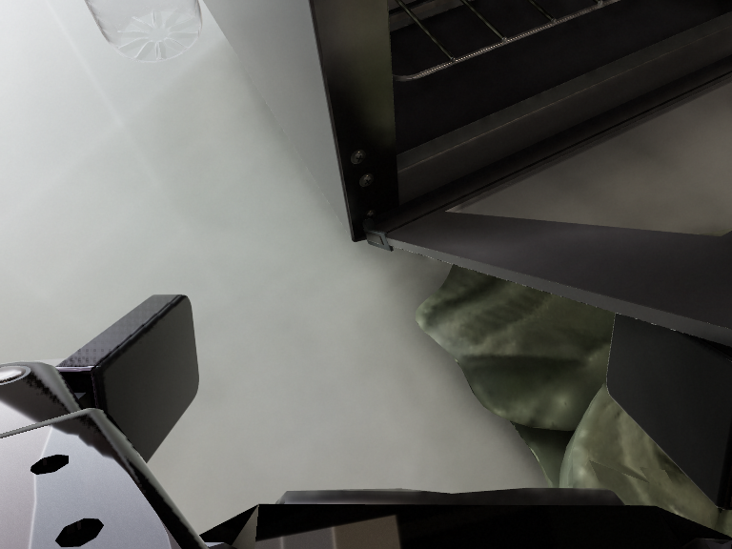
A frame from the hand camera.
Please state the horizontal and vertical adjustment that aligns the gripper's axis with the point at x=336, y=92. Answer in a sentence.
The alignment correction needed for the point at x=336, y=92 in the tool frame is 0.7 inches to the left and 2.3 inches up.
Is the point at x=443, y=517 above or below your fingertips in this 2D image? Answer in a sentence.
The point at x=443, y=517 appears below the fingertips in the 2D image.
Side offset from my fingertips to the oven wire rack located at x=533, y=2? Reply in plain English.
2.4 inches to the right to line up with the oven wire rack located at x=533, y=2.
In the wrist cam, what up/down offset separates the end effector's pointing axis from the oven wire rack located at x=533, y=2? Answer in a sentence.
Nudge it 3.9 inches up.
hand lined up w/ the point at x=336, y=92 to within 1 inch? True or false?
false
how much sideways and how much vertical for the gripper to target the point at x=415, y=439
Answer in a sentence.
Translate 0.5 inches to the right and 3.1 inches down.
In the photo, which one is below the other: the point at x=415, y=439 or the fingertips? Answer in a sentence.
In the photo, the point at x=415, y=439 is below the fingertips.
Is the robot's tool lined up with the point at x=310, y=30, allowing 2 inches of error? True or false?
false
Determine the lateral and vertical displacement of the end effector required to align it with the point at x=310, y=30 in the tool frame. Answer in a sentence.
To line the gripper up with the point at x=310, y=30 in its own frame, it should move 1.0 inches to the left and 2.9 inches up.
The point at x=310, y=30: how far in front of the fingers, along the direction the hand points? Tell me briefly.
Approximately 2.1 inches.
